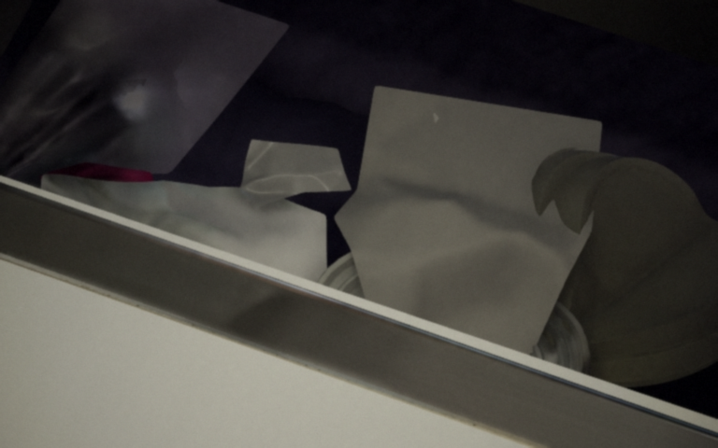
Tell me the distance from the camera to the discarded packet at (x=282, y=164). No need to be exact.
Approx. 59 centimetres.
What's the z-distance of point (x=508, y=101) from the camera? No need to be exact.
Approx. 70 centimetres.
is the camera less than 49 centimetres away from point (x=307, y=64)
No.
